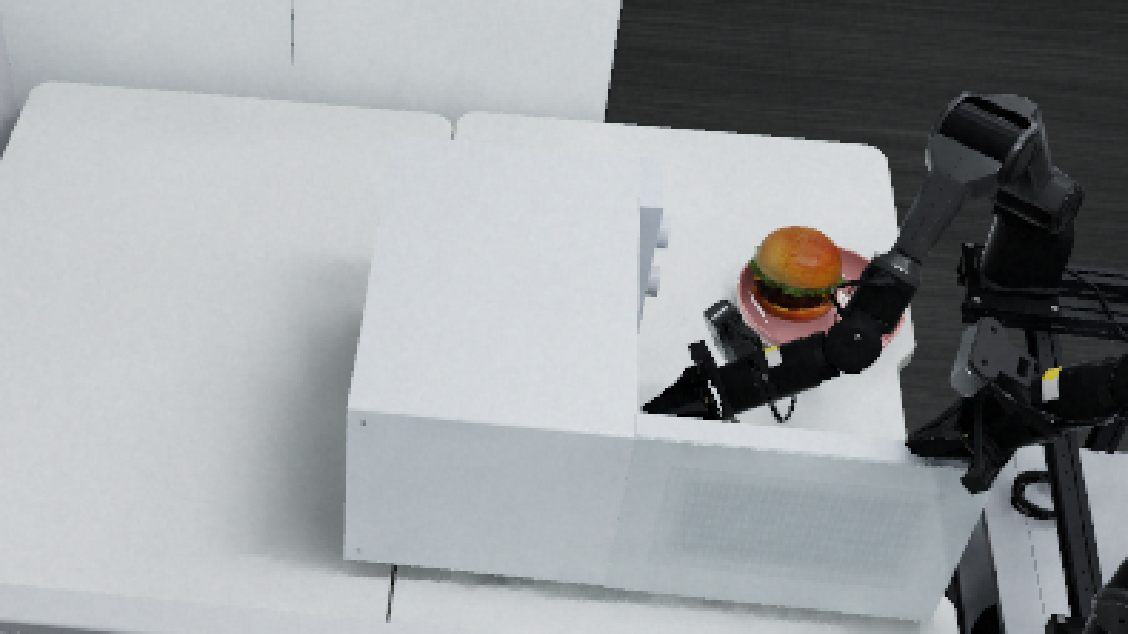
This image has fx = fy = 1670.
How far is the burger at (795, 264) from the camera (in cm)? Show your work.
Actual size: about 11.9 cm
Edges: (791, 225), (802, 322)
Apparent size = sqrt((802 - 791)^2 + (322 - 225)^2) = 98 px
Distance from the camera = focal length * actual size / apparent size = 1670 * 11.9 / 98 = 202.8 cm
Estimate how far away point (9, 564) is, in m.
1.779
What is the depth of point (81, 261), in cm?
210.9
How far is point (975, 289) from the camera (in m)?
2.080
